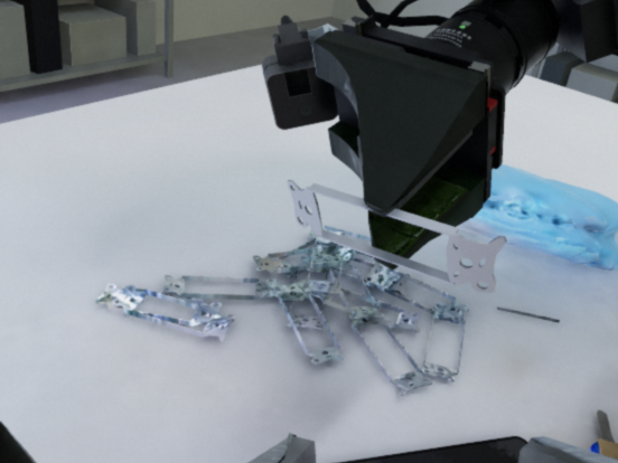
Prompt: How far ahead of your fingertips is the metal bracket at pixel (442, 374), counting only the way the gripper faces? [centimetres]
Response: around 31.5 cm

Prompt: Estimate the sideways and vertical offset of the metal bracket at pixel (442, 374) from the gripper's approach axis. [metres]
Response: right by 0.061 m / down by 0.286 m

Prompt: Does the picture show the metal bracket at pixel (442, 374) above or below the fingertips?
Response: above

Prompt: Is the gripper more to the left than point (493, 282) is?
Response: yes

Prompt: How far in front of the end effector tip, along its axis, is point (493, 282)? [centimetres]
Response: around 13.3 cm

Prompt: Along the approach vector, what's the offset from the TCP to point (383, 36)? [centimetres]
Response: around 25.7 cm

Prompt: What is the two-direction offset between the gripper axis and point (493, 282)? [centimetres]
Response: right by 4.6 cm / down by 6.2 cm

